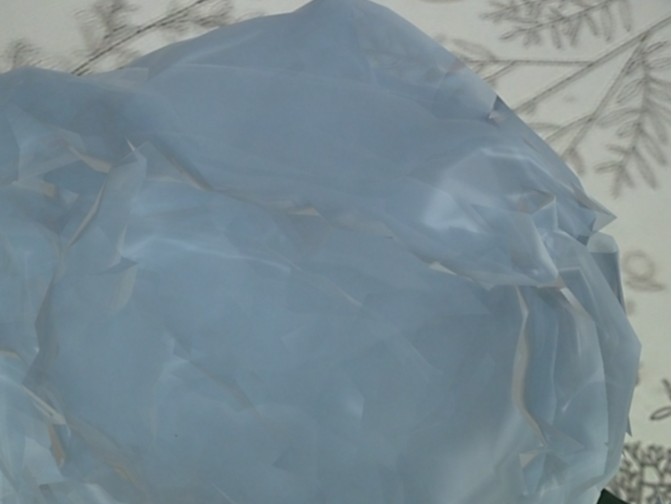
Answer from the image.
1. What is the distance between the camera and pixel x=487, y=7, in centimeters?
22.2 cm
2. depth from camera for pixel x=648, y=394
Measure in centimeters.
18.2 cm
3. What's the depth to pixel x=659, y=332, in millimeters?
188 mm
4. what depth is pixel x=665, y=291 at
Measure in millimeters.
192 mm
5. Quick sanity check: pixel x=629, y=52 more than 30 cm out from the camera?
no
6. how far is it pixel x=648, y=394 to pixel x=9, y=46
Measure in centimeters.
15.1 cm
